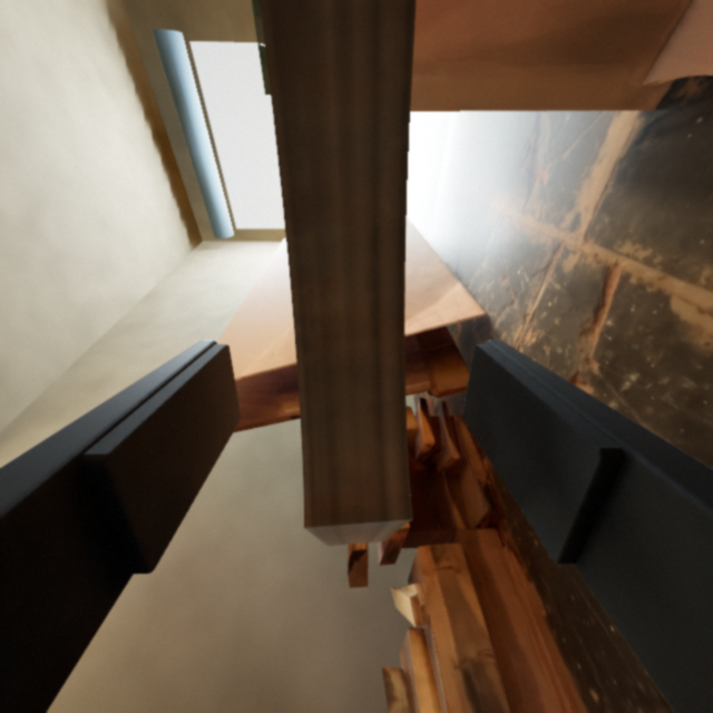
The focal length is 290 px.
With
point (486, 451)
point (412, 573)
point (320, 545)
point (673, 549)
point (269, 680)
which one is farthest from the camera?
point (320, 545)

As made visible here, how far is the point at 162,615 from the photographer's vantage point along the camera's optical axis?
129.2 cm

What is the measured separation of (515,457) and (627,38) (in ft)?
2.19

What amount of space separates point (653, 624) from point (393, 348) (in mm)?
48

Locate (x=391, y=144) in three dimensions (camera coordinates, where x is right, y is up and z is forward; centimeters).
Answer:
(0.6, 3.4, 4.6)

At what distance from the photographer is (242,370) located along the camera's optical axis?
1202mm

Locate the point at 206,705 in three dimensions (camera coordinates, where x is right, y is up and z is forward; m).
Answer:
(-0.567, -1.321, 1.100)

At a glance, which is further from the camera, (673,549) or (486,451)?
(486,451)

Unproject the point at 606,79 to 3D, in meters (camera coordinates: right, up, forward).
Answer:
(0.375, 0.415, 0.436)

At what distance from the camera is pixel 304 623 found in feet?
4.19

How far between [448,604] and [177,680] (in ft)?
3.97

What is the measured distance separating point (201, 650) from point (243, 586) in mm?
240

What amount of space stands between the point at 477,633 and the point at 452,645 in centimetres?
6.9

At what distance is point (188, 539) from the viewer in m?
1.52

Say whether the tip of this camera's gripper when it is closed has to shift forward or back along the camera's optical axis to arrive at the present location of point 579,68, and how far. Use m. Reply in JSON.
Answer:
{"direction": "forward", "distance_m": 0.346}

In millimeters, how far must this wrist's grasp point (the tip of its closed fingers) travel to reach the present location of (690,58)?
669

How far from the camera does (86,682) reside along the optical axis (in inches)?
44.91

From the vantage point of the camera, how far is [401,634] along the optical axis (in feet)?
4.11

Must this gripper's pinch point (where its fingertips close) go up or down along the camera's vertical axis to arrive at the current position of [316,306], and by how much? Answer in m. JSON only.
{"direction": "up", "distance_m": 0.016}

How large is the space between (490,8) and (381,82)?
0.55m

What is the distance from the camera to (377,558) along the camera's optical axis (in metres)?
1.46

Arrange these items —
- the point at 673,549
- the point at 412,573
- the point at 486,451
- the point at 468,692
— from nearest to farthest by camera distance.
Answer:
the point at 673,549 < the point at 486,451 < the point at 468,692 < the point at 412,573

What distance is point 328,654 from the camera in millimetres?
1205

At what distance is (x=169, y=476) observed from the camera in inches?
1.90

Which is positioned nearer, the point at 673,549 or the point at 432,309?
the point at 673,549

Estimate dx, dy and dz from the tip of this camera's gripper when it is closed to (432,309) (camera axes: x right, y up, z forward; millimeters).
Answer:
(306, 196, 1085)
